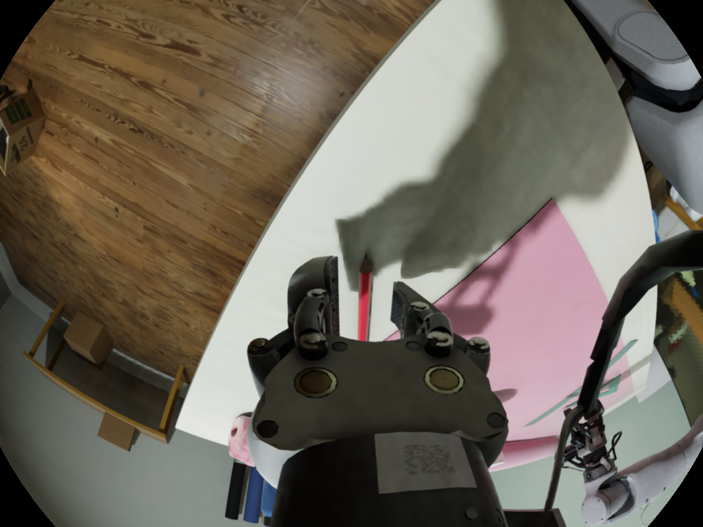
[request] In the wrist camera image, what side-to-side and up-down translation aligns the tool tip with the red pencil (cm)? Round it.
[reply] Right: 0 centimetres, down: 3 centimetres.
[request] what's the side-to-side gap from the fingers to the spot at pixel 520,348
I need it in cm. Round it.
[reply] Right: 18 centimetres.
[request] What about the spot at pixel 233,348, within 28 centimetres of the jaw tips? (yes/no)
[reply] Yes.
[request] How far ahead along the tool axis is the red pencil from the TCP (cm)? Round it.
[reply] Approximately 2 centimetres.
[request] Does the TCP fall short of the spot at pixel 520,348 after 10 centimetres along its heading? (yes/no)
[reply] No.
[request] by how far is the spot at pixel 368,261 above or below the gripper axis in the wrist cam image
I need it in cm. Round it.
[reply] Up: 2 centimetres.
